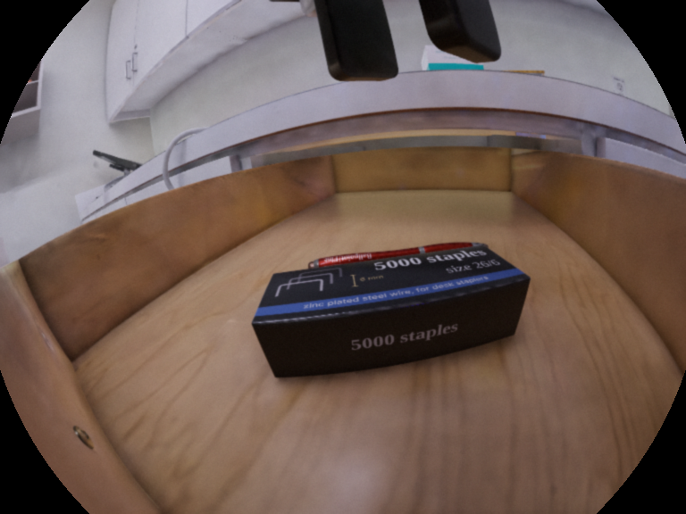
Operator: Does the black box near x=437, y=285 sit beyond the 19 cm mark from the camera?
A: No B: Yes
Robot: A
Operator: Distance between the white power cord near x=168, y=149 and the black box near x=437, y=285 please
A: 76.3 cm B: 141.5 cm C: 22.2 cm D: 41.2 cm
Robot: D
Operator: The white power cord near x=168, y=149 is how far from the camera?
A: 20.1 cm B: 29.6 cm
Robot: B
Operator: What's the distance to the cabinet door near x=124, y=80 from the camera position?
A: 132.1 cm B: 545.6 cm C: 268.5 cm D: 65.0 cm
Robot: D
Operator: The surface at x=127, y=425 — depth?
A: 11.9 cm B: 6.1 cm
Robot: B
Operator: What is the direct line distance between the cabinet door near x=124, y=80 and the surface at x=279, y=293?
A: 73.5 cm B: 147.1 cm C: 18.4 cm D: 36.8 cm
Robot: B
